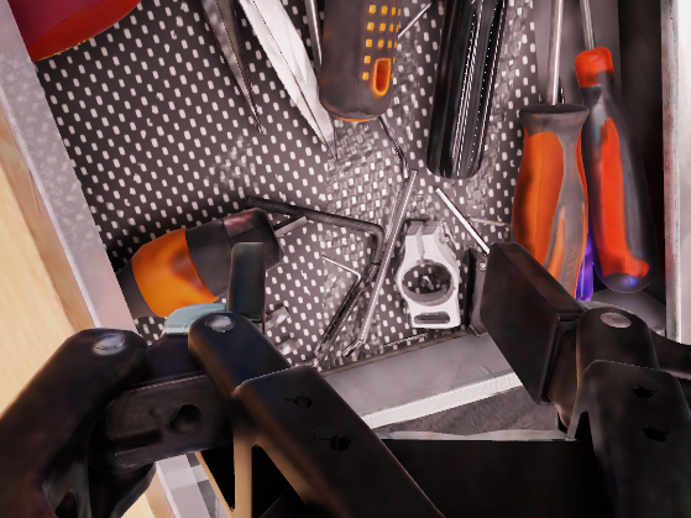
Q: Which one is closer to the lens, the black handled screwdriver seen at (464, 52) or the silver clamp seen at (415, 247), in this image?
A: Looks like the black handled screwdriver.
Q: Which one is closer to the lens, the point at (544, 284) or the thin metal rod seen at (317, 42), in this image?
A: Looks like the point at (544, 284).
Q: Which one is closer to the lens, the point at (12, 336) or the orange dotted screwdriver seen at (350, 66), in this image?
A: Looks like the point at (12, 336).
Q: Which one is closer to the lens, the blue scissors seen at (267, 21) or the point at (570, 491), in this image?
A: Looks like the point at (570, 491).
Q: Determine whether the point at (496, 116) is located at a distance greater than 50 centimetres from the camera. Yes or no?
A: no
